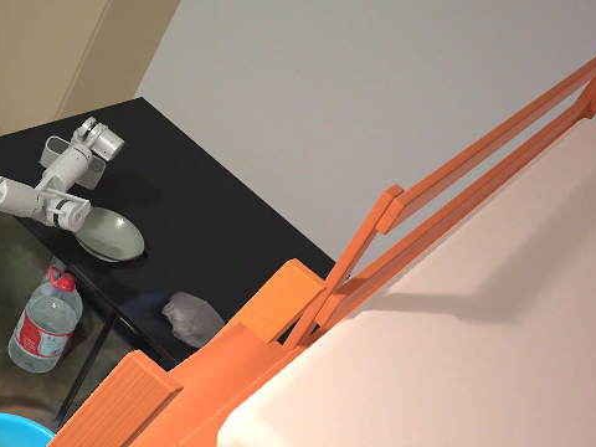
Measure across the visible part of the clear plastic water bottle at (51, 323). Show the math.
True span: about 16.5 cm
Edges: (23, 309), (71, 333)
Span in the image = sqrt((71 - 23)^2 + (333 - 309)^2) = 54 px
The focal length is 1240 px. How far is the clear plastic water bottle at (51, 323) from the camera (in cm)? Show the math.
Distance = focal length * true span / span in the image = 1240 * 16.5 / 54 = 378.9 cm
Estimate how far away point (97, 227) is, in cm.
332.4
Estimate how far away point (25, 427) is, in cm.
316.6
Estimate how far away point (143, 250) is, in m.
3.274
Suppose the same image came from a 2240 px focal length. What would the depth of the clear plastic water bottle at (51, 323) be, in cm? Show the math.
Distance = focal length * true span / span in the image = 2240 * 16.5 / 54 = 684.4 cm
